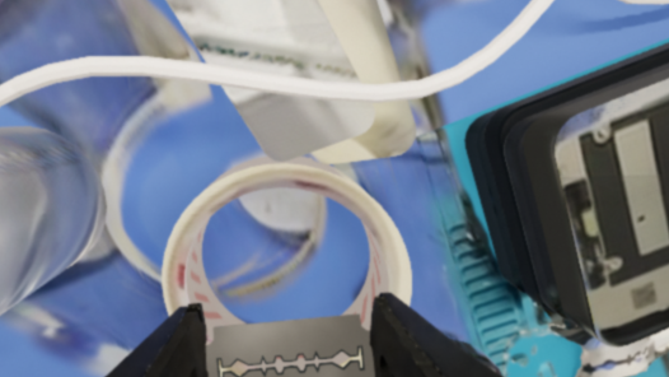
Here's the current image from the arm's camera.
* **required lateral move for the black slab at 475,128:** right
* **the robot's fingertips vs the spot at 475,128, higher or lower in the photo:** lower
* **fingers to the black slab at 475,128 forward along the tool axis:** 8.1 centimeters
